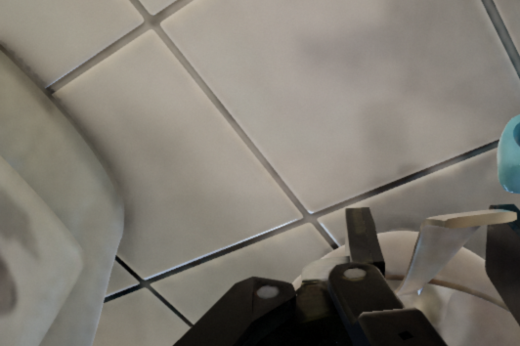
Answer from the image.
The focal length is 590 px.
sideways and up-down end effector shift to the spot at pixel (491, 61): 3.2 cm to the right, then 4.3 cm up.
claw alignment to the spot at pixel (231, 30): 6.4 cm to the left, then 5.2 cm up.
the spot at pixel (203, 208) lateral offset from jaws: 8.5 cm to the left.
TCP advance needed to reach the spot at pixel (231, 30): 7.3 cm.
